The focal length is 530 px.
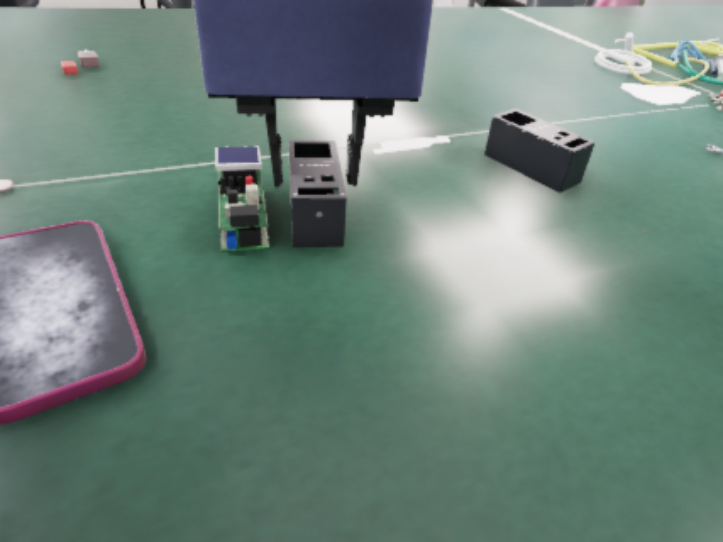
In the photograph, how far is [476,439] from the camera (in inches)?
11.03

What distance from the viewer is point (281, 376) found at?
1.008 feet

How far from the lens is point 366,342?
33.2 cm

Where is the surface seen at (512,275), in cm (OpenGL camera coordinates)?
(11.4, -0.3, -39.6)

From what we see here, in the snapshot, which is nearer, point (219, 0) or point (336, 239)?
point (219, 0)

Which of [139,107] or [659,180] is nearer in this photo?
[659,180]

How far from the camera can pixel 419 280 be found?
38.4 centimetres

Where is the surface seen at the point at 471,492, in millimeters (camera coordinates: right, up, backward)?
(54, -108, -257)

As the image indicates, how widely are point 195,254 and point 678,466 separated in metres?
0.33

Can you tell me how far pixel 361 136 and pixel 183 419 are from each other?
0.763ft

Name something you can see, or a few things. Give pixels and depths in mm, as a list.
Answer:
- green circuit board (246, 234): 392 mm
- dark grey enclosure (315, 163): 423 mm
- white paper scrap (669, 92): 770 mm
- red cased phone (31, 349): 300 mm
- white coiled cable (627, 53): 901 mm

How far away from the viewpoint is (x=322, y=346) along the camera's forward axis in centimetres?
32.8

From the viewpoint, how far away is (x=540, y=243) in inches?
17.04

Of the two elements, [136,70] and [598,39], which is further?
[598,39]

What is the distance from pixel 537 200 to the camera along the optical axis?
489 mm

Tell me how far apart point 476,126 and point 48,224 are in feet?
1.47

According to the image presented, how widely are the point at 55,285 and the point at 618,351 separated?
14.26 inches

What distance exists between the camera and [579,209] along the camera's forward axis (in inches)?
18.96
